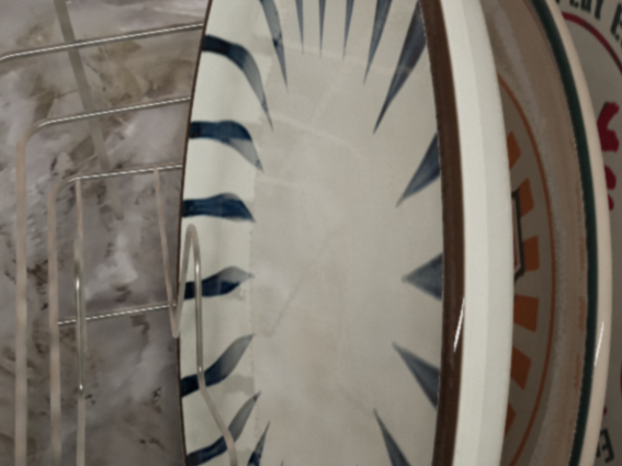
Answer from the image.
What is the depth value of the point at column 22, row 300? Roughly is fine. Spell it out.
twenty-nine centimetres
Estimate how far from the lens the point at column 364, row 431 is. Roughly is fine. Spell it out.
nineteen centimetres
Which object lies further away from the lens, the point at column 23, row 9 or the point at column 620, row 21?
the point at column 23, row 9
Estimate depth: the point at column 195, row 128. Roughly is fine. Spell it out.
thirty-one centimetres
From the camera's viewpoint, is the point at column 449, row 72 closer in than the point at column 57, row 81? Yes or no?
yes
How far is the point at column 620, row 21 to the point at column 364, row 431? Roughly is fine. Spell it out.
ten centimetres
